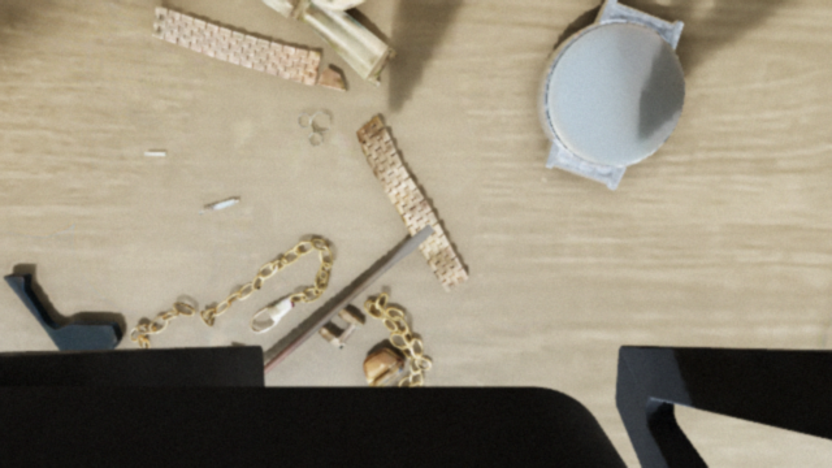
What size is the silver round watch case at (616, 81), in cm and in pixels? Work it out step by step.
Real size ~ 4.5 cm
Opposite edges: (616, 22), (616, 165)
Size in the image = 165 - 22 = 143 px
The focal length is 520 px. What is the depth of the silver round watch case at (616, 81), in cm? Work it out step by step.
Depth = focal length * real size / size in the image = 520 * 4.5 / 143 = 16.4 cm
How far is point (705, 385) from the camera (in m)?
0.082
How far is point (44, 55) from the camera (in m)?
0.172
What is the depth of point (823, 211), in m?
0.189
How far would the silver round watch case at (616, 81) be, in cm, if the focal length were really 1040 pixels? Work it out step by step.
Depth = focal length * real size / size in the image = 1040 * 4.5 / 143 = 32.7 cm
